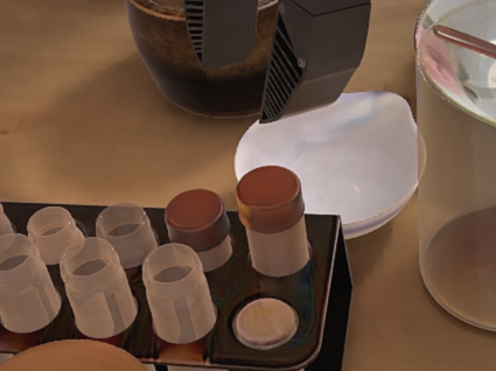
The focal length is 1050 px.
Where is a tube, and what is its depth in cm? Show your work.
Pixel: (173, 320)
Endpoints: (165, 244), (190, 342)
Size in the image = √((190 - 165)² + (342 - 244)²) = 101 px
Actual size ≈ 4.8 cm
Distance = focal length × actual size / size in the image = 1050 × 4.8 / 101 = 49.9 cm
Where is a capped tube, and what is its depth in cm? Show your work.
Pixel: (270, 259)
Endpoints: (251, 253), (307, 243)
Size in the image = √((307 - 251)² + (253 - 243)²) = 57 px
Actual size ≈ 2.8 cm
Distance = focal length × actual size / size in the image = 1050 × 2.8 / 57 = 51.6 cm
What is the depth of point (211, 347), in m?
0.486
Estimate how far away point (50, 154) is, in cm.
72.6
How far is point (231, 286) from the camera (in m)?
0.511
